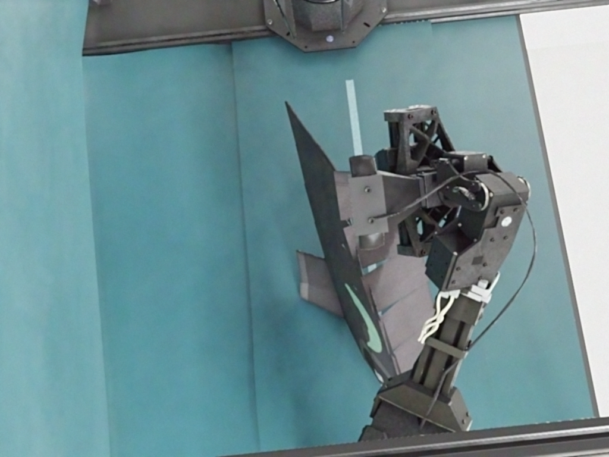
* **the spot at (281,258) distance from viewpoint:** 6.2 feet
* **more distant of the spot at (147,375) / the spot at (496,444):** The spot at (147,375)
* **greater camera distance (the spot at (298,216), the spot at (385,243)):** The spot at (298,216)
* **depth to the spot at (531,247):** 6.2 feet
